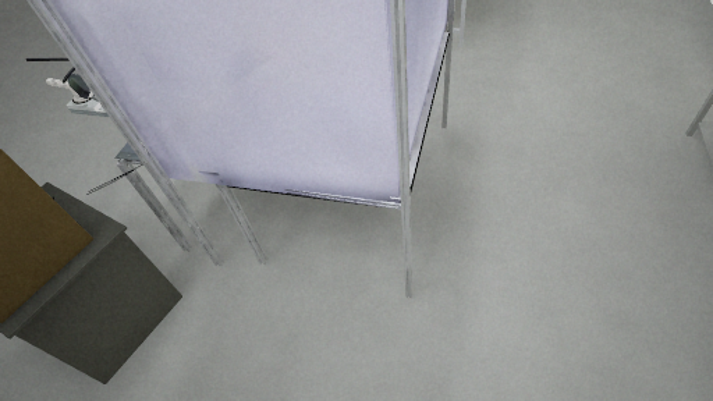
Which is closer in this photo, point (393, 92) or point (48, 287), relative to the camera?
point (393, 92)

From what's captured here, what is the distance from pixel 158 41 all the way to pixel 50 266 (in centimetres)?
101.0

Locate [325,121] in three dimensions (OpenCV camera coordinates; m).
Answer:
(-0.100, -0.252, 1.399)

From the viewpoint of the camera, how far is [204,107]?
4.907ft

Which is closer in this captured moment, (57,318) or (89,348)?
(57,318)

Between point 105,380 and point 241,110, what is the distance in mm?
1513

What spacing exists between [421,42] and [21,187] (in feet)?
4.925

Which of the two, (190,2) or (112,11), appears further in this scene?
(112,11)

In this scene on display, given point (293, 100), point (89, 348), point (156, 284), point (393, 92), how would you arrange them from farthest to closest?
point (156, 284) → point (89, 348) → point (293, 100) → point (393, 92)

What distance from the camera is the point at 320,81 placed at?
1.276m

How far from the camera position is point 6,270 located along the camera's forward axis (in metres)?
1.552

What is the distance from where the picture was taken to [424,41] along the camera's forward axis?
1.688m

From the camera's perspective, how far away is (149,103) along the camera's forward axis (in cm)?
155.2

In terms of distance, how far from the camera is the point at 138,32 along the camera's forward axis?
4.302 feet

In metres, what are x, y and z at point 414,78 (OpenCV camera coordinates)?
(0.210, -0.443, 1.587)

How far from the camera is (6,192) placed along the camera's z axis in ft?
4.813

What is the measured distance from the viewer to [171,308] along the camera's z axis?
227.0cm

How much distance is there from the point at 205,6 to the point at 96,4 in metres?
0.362

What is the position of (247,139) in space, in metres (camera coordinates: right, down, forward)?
(-0.393, -0.218, 1.569)

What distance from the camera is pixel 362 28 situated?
1.110 m

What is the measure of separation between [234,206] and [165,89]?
25.75 inches

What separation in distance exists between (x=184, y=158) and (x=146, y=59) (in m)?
0.464

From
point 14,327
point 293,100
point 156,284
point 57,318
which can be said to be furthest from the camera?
point 156,284
